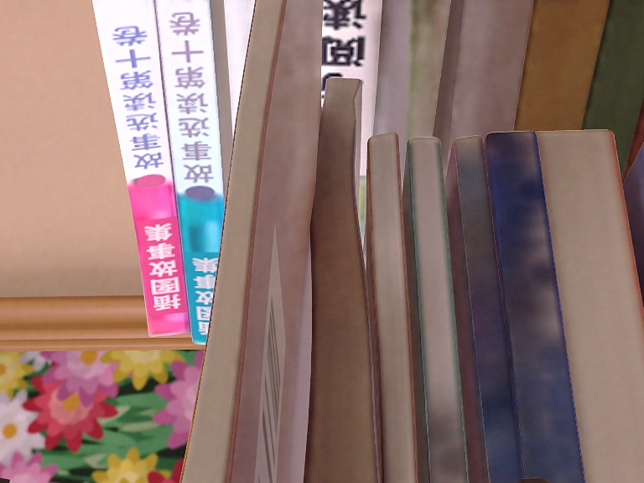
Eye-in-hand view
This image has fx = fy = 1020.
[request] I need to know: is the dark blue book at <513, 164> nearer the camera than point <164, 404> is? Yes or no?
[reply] yes
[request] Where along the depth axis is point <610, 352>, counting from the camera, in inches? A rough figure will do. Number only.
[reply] 7
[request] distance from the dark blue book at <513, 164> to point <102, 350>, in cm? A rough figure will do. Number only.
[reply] 80
